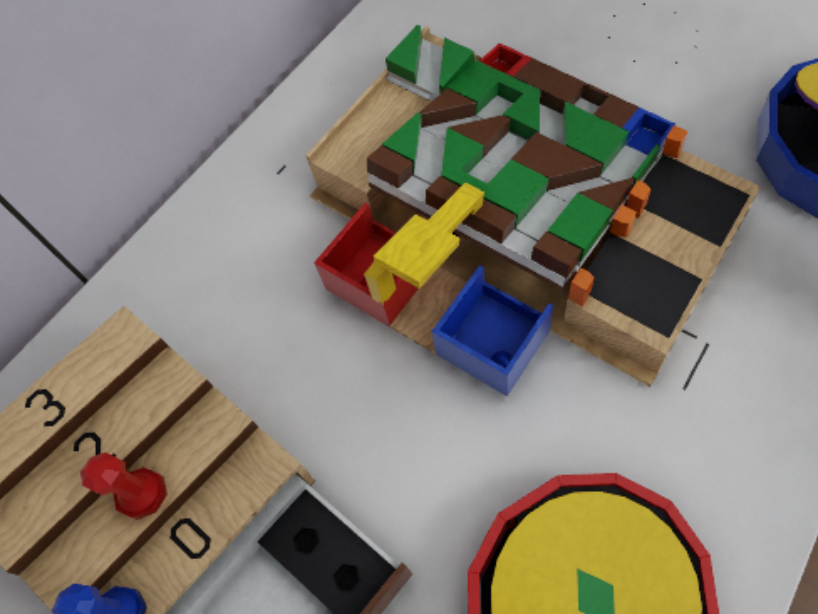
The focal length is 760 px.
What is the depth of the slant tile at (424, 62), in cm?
65.9
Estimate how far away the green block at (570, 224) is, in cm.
55.2
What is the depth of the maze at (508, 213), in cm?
61.1
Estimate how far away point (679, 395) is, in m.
0.561
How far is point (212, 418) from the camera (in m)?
0.488
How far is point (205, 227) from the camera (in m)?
0.627
